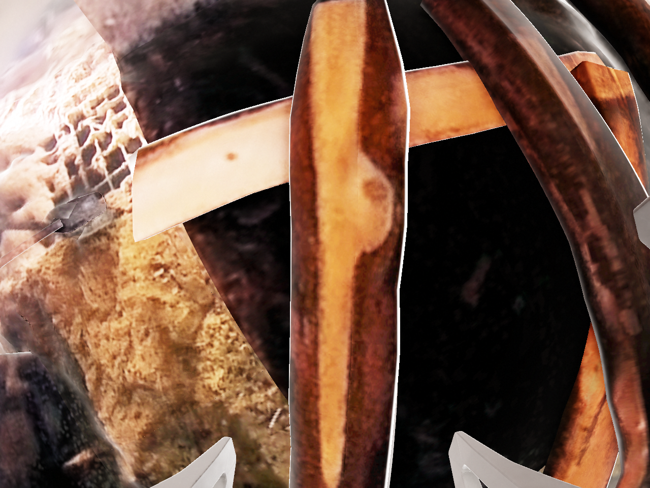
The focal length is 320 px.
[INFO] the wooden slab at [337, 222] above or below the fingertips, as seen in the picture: above
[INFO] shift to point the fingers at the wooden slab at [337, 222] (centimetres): left: 0.1, up: 7.7
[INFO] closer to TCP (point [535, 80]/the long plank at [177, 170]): long plank at [177, 170]
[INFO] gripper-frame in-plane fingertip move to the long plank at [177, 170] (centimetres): left: 11.0, up: 11.0
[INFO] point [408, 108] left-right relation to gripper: right
